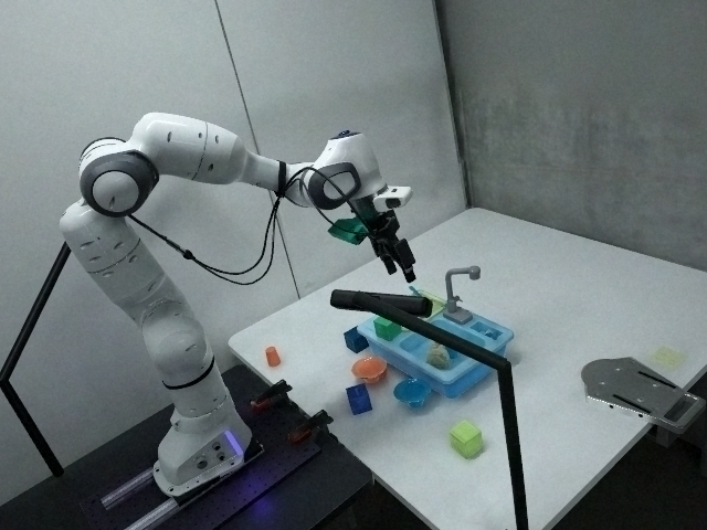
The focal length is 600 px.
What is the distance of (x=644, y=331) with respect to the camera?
1637 millimetres

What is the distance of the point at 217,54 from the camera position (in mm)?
1749

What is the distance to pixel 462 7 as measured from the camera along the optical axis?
2171mm

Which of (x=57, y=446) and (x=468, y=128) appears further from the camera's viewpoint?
(x=468, y=128)

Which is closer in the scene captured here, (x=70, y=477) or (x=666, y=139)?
(x=70, y=477)

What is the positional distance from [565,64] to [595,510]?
150.4 cm

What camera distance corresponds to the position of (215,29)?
5.663 feet

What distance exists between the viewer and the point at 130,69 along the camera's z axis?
5.336ft

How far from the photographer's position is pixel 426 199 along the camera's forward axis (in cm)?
241.3

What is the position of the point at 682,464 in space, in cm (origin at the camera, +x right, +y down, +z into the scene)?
(117.8, 71.5, 209.4)

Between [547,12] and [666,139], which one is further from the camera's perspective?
[547,12]

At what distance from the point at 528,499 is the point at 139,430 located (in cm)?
96.2

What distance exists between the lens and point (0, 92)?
1.47 meters

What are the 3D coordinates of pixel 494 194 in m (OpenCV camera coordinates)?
(0.585, -0.291, 2.454)

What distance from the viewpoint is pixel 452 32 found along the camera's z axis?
2263 mm

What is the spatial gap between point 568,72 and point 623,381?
103.1cm

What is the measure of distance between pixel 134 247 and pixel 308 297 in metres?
1.12
